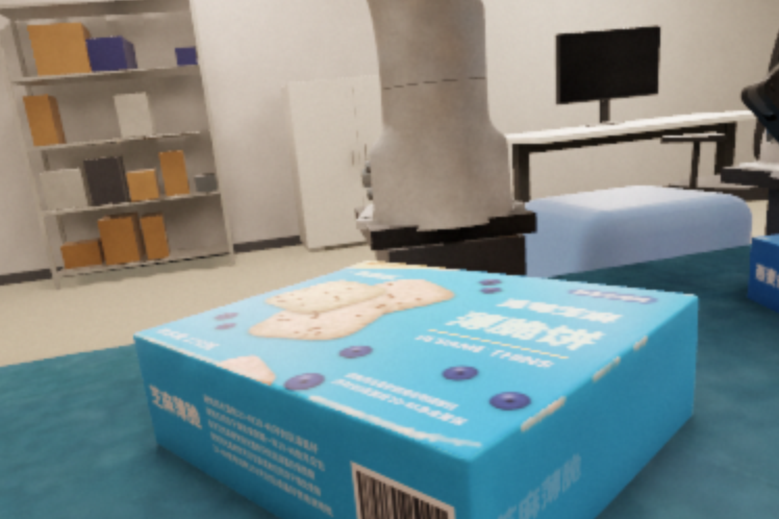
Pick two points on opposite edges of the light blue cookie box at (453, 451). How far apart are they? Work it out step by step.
True span ≈ 17.7 cm
Endpoints: (152, 420), (639, 471)
Span in pixels = sqrt((639 - 152)^2 + (471 - 420)^2) = 490 px
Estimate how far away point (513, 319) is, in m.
0.216
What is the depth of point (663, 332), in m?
0.203
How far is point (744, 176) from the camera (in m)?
0.801
